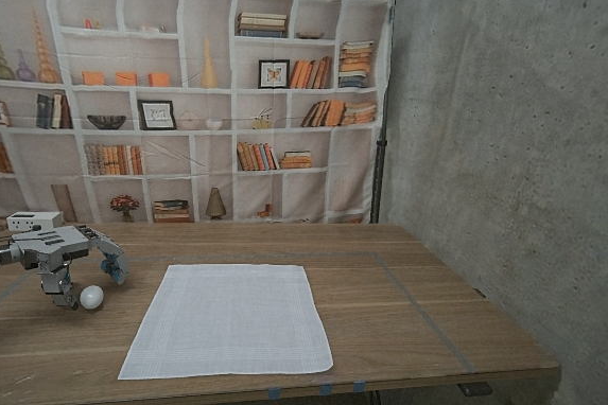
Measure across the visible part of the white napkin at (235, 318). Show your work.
Actual size ~ 40.8 cm
Edge pixels: (141, 322), (319, 316)
Size in the image = sqrt((319 - 141)**2 + (322 - 316)**2) = 178 px
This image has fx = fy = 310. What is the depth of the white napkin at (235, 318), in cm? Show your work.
Distance = focal length * actual size / size in the image = 310 * 40.8 / 178 = 71.1 cm
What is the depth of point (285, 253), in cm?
103.8
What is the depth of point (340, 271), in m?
0.957
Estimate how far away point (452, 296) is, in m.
0.877
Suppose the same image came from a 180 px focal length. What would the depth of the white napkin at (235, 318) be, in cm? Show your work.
Distance = focal length * actual size / size in the image = 180 * 40.8 / 178 = 41.3 cm
